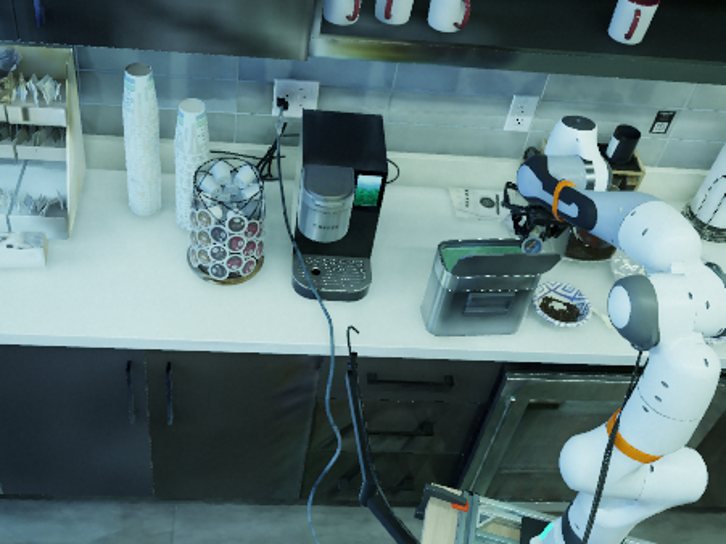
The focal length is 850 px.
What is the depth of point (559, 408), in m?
2.170
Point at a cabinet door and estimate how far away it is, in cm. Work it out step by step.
Pixel: (269, 398)
Edge pixels: (149, 422), (310, 426)
Size in pixels = √((310 - 149)² + (426 - 422)²) = 161 px
True size ≈ 42.2 cm
Depth = focal length · true size / size in pixels = 850 · 42.2 / 161 = 222.8 cm
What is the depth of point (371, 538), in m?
2.596
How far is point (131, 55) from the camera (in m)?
2.145
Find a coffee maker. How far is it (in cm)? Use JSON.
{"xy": [342, 210], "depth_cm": 190.5}
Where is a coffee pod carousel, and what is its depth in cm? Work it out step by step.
Pixel: (227, 237)
Edge pixels: (190, 220), (263, 223)
Size in pixels = √((263 - 190)² + (223 - 220)²) = 73 px
True size ≈ 17.6 cm
Depth = focal length · true size / size in pixels = 850 · 17.6 / 73 = 204.9 cm
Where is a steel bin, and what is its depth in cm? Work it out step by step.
Pixel: (495, 290)
Edge pixels: (490, 238), (490, 334)
Size in pixels = 334 - 238 = 96 px
True size ≈ 23.9 cm
Depth = focal length · true size / size in pixels = 850 · 23.9 / 96 = 211.6 cm
